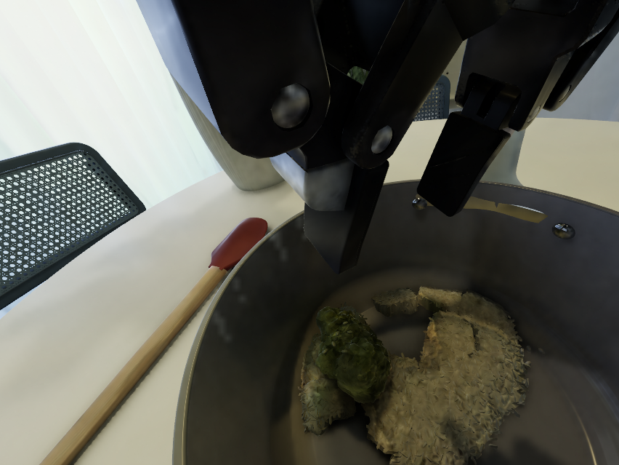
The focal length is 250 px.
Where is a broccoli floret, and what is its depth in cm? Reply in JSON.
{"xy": [370, 370], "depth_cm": 13.9}
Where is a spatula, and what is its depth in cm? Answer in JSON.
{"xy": [96, 415], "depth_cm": 18.0}
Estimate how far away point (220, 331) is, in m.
0.104
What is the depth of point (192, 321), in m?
0.248
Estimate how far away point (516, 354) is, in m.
0.166
